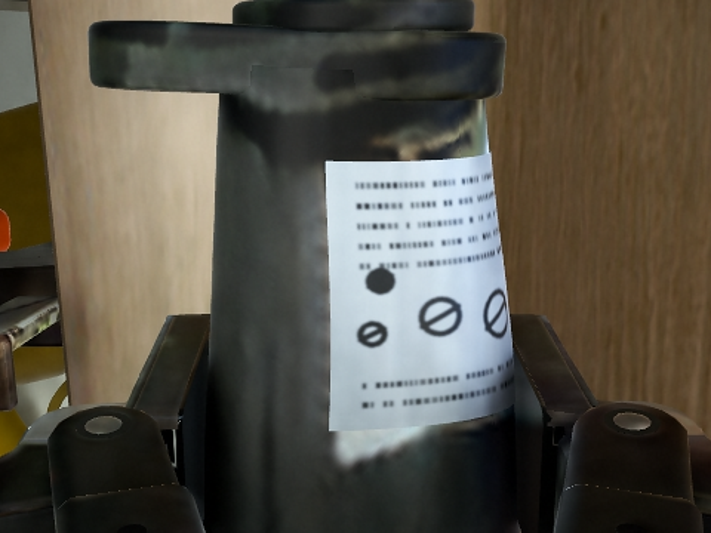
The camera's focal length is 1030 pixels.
Query: Tell me how far into the scene the surface at (606, 483) sits, measured from the camera. Measure in cm. Number only.
Result: 9.9
Query: how far away is the surface at (606, 31) from the camera in this shot
Measure in cm. Number only.
Result: 22.6
Query: Please tell me the depth of the surface at (160, 141) as seen from the camera. Measure in cm. Number only.
Result: 24.4
Query: Need the farther of the surface at (36, 163) and the surface at (296, 290) from the camera.
Result: surface at (36, 163)
Query: Out of the surface at (471, 159) and the surface at (73, 242), which is closer in?
Result: surface at (471, 159)
